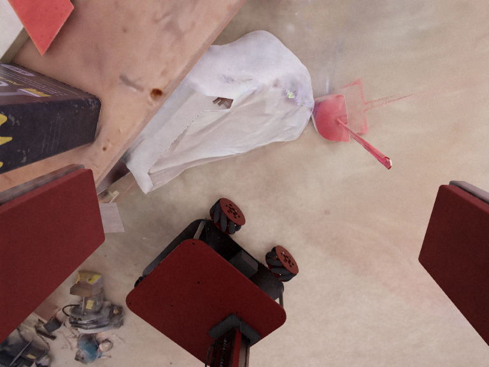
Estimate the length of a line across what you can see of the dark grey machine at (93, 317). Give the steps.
True size ≈ 21.6 cm
Opposite edges: (90, 297), (96, 332)
Apparent size = sqrt((96 - 90)^2 + (332 - 297)^2) = 36 px
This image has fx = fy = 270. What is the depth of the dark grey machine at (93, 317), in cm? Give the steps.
Depth = focal length * true size / apparent size = 270 * 21.6 / 36 = 162.0 cm
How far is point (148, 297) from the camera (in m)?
1.249
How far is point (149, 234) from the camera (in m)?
1.530
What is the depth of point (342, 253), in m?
1.475
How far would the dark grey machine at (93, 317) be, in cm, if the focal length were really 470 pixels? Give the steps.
Depth = focal length * true size / apparent size = 470 * 21.6 / 36 = 282.0 cm
